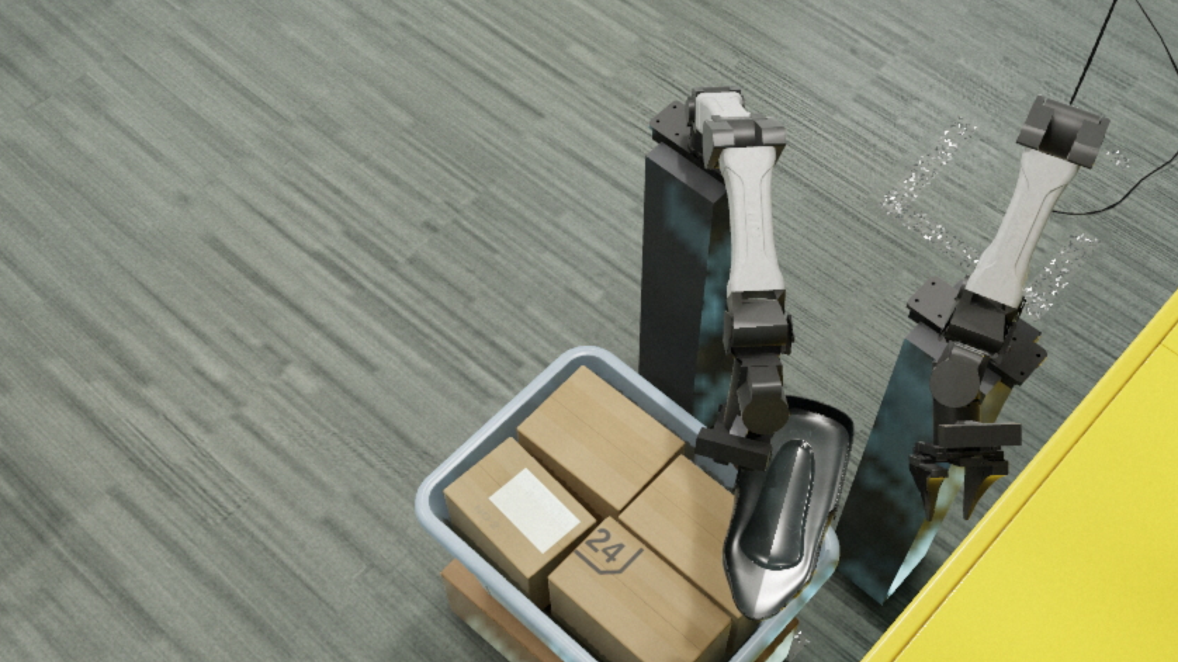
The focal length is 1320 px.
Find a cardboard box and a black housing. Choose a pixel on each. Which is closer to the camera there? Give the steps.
Cardboard box: pixel (613, 565), depth ≈ 203.9 cm
Black housing: pixel (820, 437), depth ≈ 183.4 cm
Depths: 183.4 < 203.9
Closer: black housing
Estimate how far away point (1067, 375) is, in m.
2.815
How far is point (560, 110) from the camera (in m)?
3.204
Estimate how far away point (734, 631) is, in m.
2.041
